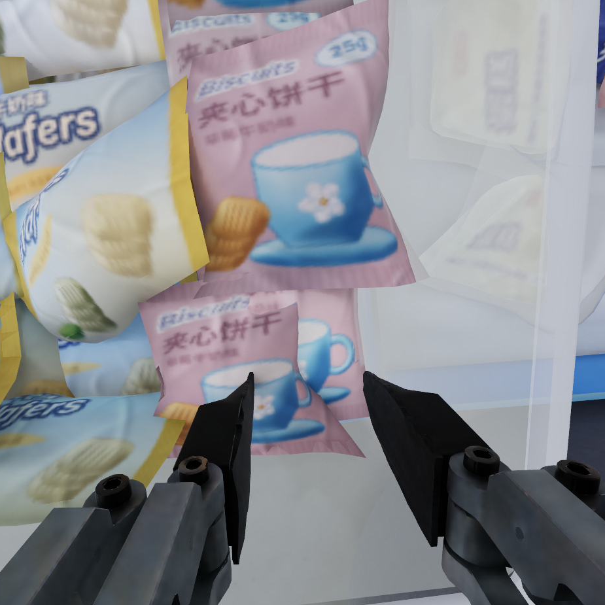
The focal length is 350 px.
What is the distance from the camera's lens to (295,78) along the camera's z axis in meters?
0.12

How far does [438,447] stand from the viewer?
0.231ft

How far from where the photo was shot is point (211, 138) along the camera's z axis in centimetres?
11.9

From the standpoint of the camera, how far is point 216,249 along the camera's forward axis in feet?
0.43

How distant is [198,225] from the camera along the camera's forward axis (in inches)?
4.41

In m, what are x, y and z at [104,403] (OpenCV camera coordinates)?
(-0.086, 0.044, 0.143)

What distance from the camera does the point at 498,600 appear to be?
0.188 feet

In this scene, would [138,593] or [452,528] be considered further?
[452,528]

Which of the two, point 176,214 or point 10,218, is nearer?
point 176,214

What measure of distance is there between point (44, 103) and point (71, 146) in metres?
0.02

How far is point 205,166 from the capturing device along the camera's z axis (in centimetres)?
12.1

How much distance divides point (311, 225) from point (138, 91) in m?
0.10

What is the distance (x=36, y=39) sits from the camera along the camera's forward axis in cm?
13.8

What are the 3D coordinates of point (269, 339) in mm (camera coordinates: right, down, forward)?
(-13, 14, 131)

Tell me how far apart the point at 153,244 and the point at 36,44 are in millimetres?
104
